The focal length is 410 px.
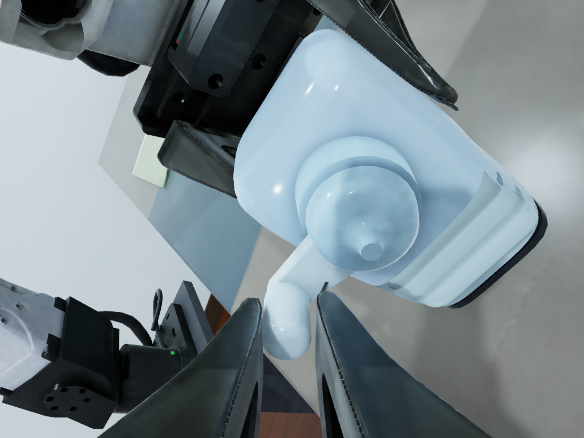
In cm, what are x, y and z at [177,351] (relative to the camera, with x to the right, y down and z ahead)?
(-11.7, 13.5, 42.0)

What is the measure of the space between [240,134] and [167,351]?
11.81 inches

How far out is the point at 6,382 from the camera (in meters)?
0.308

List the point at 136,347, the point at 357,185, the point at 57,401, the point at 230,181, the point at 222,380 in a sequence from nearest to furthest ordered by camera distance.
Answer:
the point at 222,380
the point at 357,185
the point at 230,181
the point at 57,401
the point at 136,347

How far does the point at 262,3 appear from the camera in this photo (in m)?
0.148

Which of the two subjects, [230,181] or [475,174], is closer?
[475,174]

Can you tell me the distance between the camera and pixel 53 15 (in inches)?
4.33

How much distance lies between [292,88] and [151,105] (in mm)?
95

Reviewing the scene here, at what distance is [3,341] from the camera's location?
29.3 cm

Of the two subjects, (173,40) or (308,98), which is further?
(173,40)

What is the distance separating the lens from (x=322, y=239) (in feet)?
0.293

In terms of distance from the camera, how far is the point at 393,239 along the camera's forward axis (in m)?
0.088

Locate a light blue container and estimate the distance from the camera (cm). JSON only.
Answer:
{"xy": [336, 167], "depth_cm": 9.0}

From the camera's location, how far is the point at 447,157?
102 millimetres

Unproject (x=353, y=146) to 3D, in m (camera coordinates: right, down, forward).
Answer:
(0.014, -0.017, 0.094)

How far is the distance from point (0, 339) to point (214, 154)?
9.87 inches

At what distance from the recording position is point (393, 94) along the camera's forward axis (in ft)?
0.322

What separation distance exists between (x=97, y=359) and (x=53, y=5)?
0.988 ft
